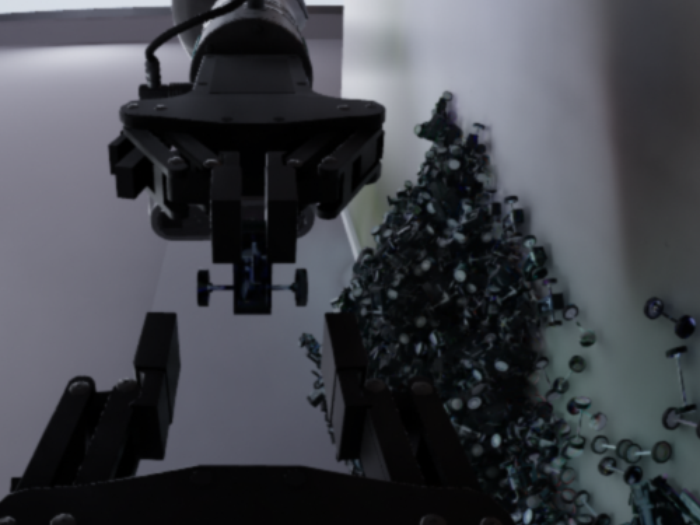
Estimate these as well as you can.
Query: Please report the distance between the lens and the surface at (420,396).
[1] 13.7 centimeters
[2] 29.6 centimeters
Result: [1]
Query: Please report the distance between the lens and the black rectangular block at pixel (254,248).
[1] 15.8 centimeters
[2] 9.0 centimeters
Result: [1]
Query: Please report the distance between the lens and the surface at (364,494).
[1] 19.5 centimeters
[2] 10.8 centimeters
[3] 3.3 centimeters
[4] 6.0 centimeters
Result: [2]
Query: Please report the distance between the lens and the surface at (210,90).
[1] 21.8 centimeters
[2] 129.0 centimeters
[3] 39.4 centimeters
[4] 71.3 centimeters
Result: [1]
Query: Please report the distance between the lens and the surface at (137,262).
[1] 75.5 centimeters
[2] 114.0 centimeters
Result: [2]
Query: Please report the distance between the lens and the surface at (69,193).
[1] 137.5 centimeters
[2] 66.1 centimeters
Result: [1]
